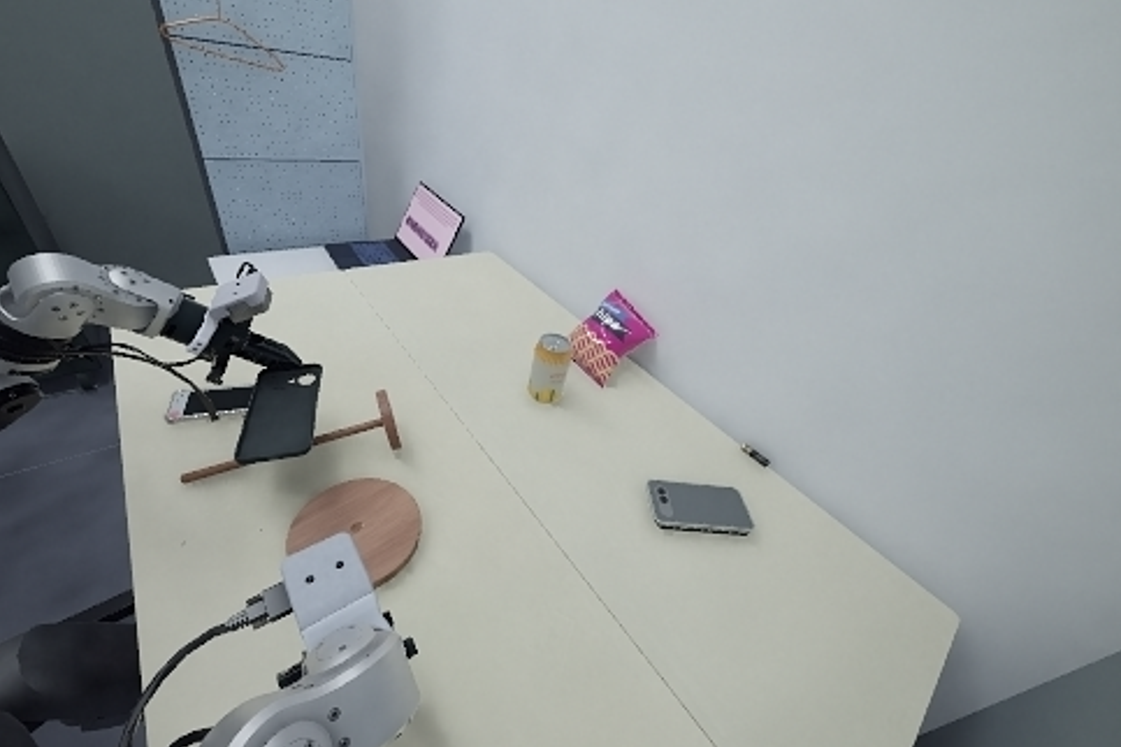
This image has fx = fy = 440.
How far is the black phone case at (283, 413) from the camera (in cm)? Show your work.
Physical size ≈ 8.0 cm
Edge pixels: (248, 409), (315, 418)
Size in pixels = √((315 - 248)² + (418 - 409)²) = 68 px
Depth = focal length × physical size / size in pixels = 440 × 8.0 / 68 = 51.8 cm
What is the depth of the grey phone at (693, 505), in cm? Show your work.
Physical size ≈ 15.0 cm
Edge pixels: (649, 501), (749, 511)
Size in pixels = √((749 - 649)² + (511 - 501)²) = 100 px
Depth = focal length × physical size / size in pixels = 440 × 15.0 / 100 = 66.0 cm
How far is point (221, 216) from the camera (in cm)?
123.0
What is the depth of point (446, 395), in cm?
74.5
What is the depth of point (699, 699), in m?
0.453
